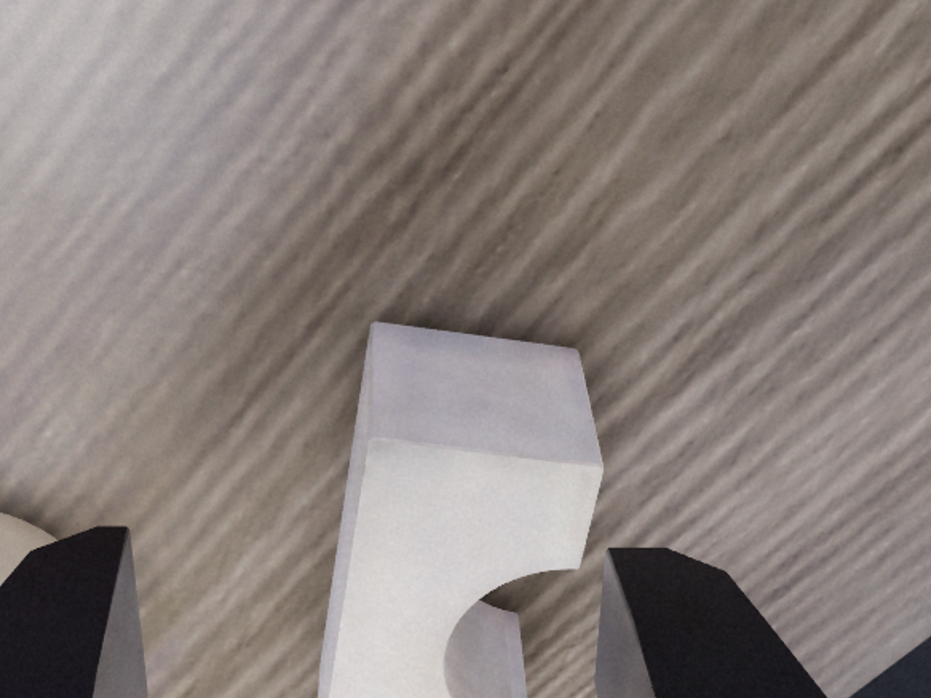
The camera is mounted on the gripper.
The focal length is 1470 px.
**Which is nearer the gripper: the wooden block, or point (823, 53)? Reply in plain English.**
For the wooden block versus point (823, 53), the item nearer the tool tip is the wooden block.

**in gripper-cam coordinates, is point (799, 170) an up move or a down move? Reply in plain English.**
In the camera picture, the vertical way to aim at point (799, 170) is up.

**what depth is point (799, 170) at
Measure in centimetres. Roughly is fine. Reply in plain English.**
Relative to the camera, point (799, 170) sits at a depth of 19 centimeters.

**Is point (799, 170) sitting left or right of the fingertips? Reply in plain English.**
To grasp point (799, 170), the jaws have to slide right.

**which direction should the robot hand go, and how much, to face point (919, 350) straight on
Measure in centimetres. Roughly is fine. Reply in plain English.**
The end effector points straight at point (919, 350) after shifting 7 centimeters right and 1 centimeter up.

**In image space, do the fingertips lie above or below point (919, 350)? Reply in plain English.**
The fingertips appear below point (919, 350) in the frame.

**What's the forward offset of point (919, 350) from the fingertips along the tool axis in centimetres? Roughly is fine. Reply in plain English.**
To be level with point (919, 350), the gripper must still advance 5 centimeters.

